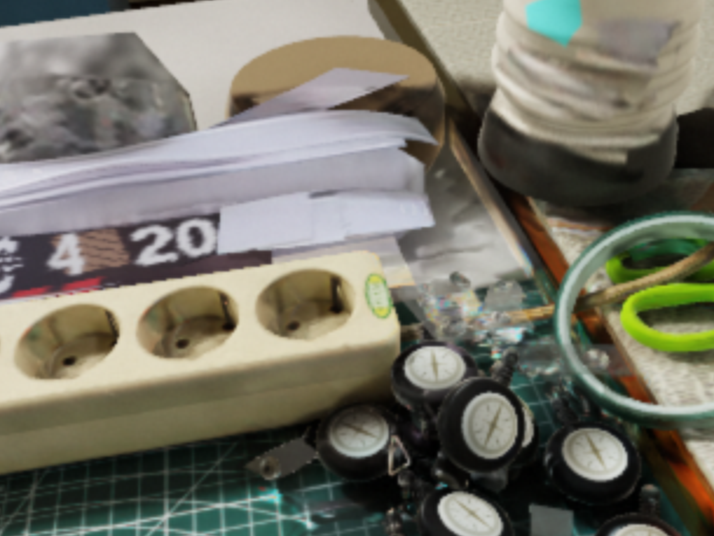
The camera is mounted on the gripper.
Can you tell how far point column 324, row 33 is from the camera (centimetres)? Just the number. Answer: 57.0
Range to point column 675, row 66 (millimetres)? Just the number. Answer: 290
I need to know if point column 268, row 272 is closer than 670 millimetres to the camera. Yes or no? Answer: yes
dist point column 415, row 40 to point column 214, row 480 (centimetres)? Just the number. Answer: 35.2
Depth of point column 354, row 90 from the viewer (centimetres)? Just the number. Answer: 37.2
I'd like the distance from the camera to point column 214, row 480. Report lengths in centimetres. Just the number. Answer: 25.5
